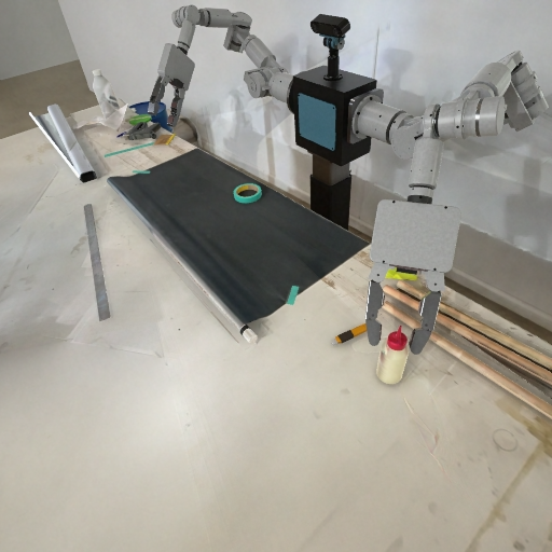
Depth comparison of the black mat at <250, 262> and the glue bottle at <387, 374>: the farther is the black mat.
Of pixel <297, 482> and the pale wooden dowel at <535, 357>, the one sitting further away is the pale wooden dowel at <535, 357>.
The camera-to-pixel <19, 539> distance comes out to 25.2 inches.
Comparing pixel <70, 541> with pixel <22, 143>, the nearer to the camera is pixel <70, 541>.
